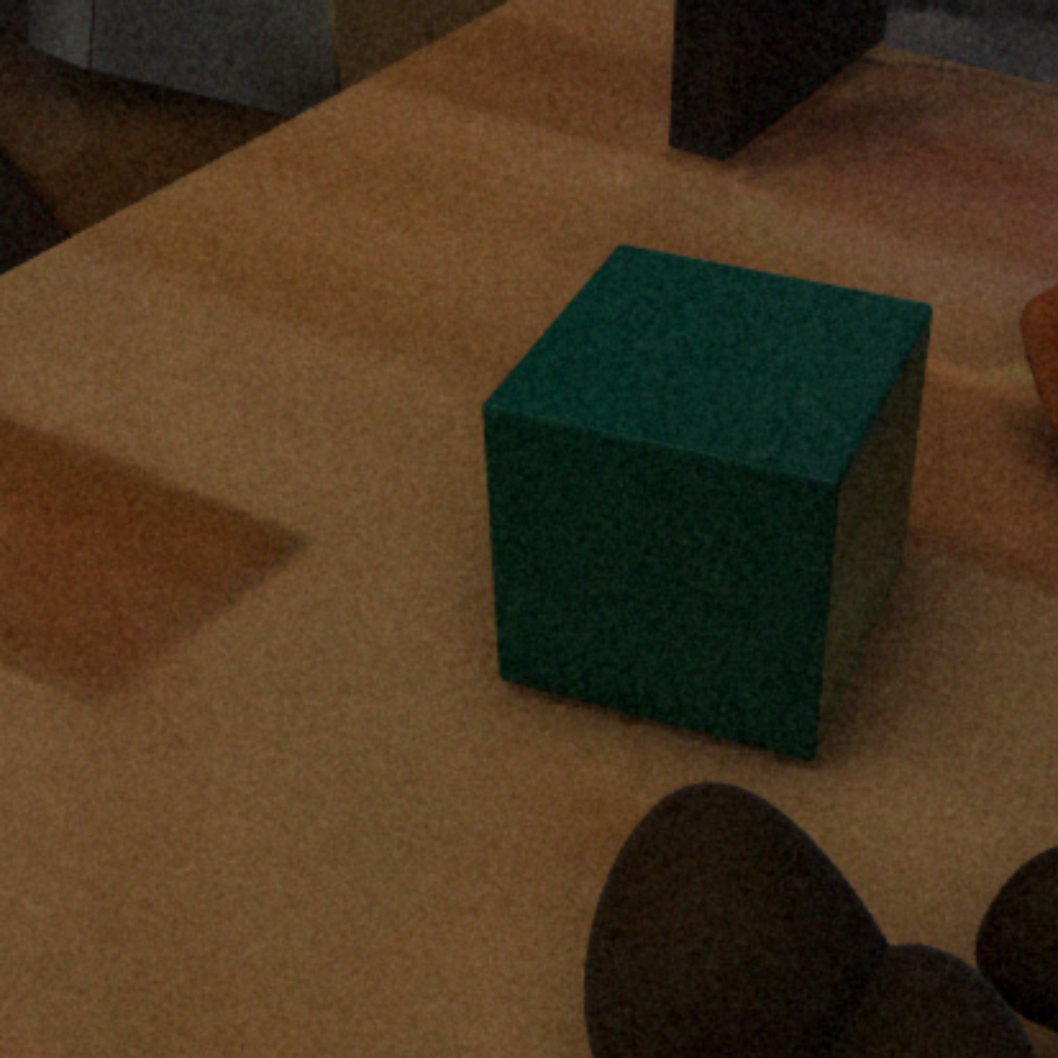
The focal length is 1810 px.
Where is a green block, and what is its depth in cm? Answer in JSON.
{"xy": [754, 518], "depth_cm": 13.8}
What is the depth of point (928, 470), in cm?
18.7
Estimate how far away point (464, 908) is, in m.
0.140
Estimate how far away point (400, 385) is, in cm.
19.8
